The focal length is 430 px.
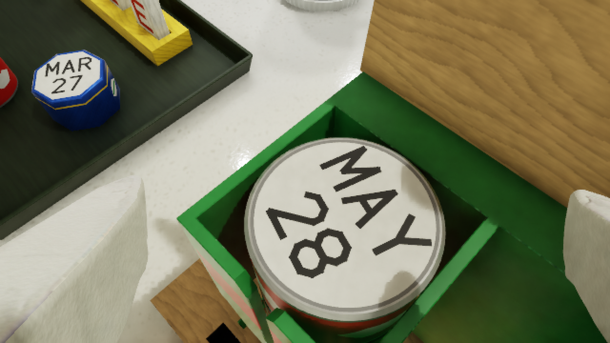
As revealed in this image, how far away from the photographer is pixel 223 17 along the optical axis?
434mm

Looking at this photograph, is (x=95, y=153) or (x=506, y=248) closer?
(x=506, y=248)

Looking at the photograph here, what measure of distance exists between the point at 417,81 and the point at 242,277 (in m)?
0.079

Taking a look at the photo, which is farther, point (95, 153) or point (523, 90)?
point (95, 153)

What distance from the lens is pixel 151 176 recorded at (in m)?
0.335

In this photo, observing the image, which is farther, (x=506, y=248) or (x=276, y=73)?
(x=276, y=73)

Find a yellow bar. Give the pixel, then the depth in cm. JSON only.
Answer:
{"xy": [167, 46], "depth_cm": 38.5}

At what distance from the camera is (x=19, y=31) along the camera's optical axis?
0.419 metres

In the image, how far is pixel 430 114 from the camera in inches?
5.44

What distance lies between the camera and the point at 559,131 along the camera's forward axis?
11.0 centimetres

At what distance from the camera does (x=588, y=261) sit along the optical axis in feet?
0.209

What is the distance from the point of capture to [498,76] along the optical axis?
0.113 m

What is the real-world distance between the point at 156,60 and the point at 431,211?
0.335m

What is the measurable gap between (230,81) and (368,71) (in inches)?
9.91

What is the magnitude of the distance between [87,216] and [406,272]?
7.5cm

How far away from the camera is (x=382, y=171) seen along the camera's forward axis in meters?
0.123

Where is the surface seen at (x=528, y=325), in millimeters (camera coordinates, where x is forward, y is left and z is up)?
(139, -72, -49)

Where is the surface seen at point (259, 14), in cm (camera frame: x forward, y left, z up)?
(43.6, 4.6, 15.8)
